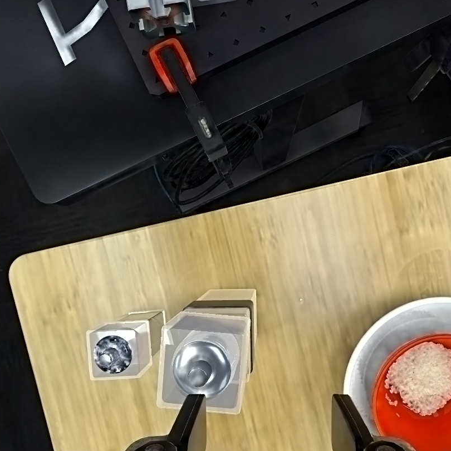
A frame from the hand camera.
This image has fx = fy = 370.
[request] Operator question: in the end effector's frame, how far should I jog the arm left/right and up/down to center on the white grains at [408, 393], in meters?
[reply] right 0.126, down 0.070
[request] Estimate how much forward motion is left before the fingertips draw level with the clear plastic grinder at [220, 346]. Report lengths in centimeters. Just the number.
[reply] 4.5
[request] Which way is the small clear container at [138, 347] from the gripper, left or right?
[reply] left
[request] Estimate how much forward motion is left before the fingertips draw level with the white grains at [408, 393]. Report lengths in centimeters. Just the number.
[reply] 18.1
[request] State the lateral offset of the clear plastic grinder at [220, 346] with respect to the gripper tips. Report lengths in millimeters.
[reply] left 25
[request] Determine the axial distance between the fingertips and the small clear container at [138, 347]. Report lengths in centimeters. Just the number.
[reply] 12.1
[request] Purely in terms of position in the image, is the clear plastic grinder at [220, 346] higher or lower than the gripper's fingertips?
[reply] higher
